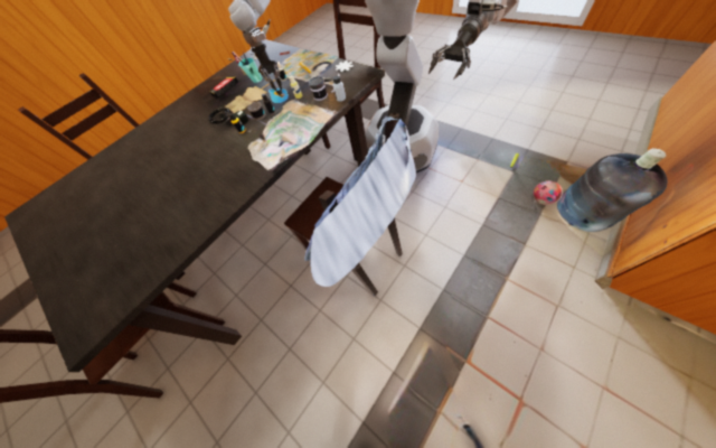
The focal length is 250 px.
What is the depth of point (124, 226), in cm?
97.1
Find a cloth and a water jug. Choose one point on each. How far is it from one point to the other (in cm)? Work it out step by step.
Cloth: pixel (376, 196), depth ≈ 81.1 cm
Water jug: pixel (618, 176), depth ≈ 122.4 cm
Offset in the image plane ≈ 121.0 cm
Depth offset = 122.4 - 81.1 = 41.3 cm
Distance = √(offset in the image plane² + depth offset²) = √(121.0² + 41.3²) = 127.9 cm
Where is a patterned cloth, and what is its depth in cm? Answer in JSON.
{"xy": [295, 70], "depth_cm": 139.1}
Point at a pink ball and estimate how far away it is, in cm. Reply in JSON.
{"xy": [542, 194], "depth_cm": 155.6}
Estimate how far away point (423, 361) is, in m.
1.292
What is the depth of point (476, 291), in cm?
142.6
